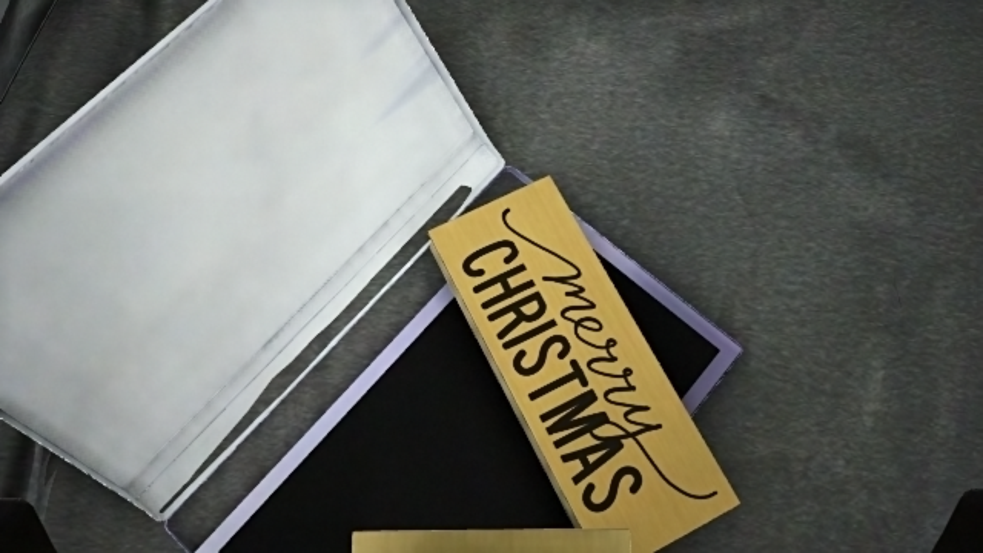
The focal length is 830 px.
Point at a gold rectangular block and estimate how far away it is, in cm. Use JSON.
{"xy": [533, 306], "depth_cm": 29.8}
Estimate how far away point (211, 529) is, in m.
0.299
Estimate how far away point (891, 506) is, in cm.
30.8
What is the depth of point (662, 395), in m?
0.289
